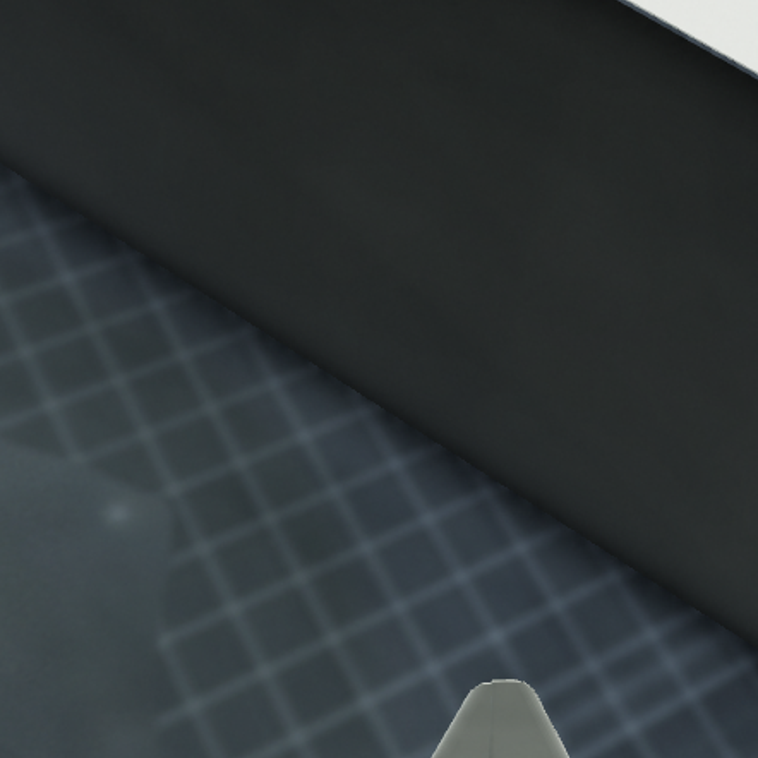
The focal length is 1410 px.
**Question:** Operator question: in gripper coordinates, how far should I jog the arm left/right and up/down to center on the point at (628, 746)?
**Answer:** 1.5 centimetres right / 5.2 centimetres down.

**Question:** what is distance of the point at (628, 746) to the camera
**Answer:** About 18.7 centimetres.

